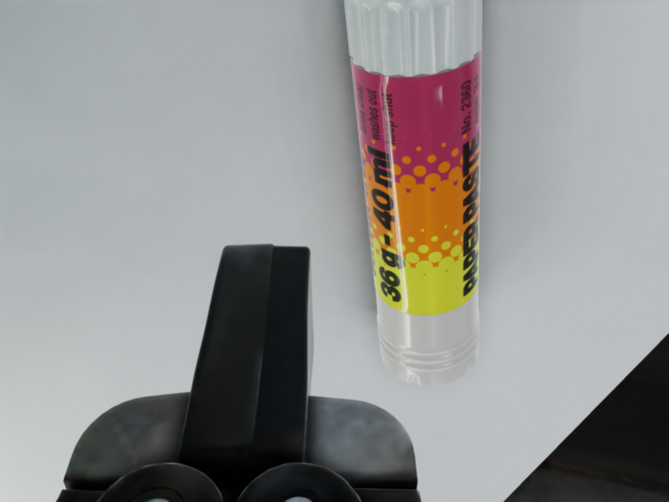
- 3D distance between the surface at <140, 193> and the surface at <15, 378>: 9.6 cm
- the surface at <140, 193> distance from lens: 19.9 cm
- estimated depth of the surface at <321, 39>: 17.2 cm
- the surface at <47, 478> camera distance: 28.5 cm
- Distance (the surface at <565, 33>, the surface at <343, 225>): 7.9 cm
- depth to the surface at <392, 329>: 19.8 cm
